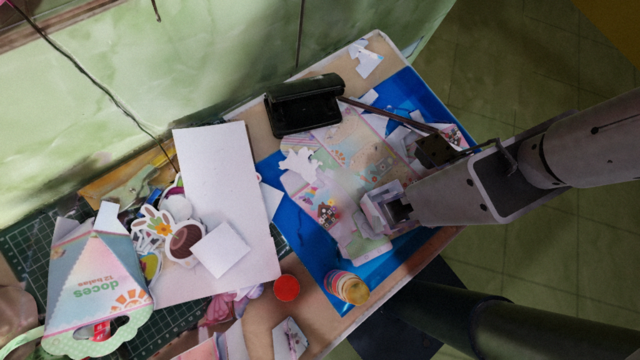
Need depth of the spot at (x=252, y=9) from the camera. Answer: Around 12.0 inches.
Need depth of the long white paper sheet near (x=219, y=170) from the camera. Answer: Around 14.9 inches.
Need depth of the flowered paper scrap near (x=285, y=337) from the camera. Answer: Around 14.2 inches.
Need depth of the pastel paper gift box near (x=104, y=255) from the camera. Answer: Around 11.9 inches.
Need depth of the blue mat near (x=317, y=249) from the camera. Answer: Around 15.5 inches.
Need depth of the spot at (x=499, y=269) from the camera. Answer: Around 60.5 inches.
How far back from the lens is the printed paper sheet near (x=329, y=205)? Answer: Around 16.0 inches.
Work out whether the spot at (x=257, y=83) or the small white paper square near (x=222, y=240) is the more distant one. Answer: The spot at (x=257, y=83).
